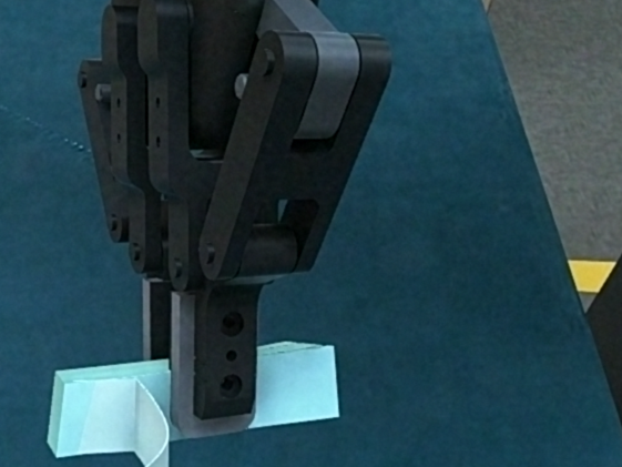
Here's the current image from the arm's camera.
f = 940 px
The vector from the surface at <135, 433> to the surface at <207, 117> has a length of 3.1 inches.
The vector from the surface at <339, 36> to the surface at <165, 403> has a length of 4.1 inches.
The vector from the surface at <140, 10> to the surface at <220, 383> has a length of 3.6 inches.
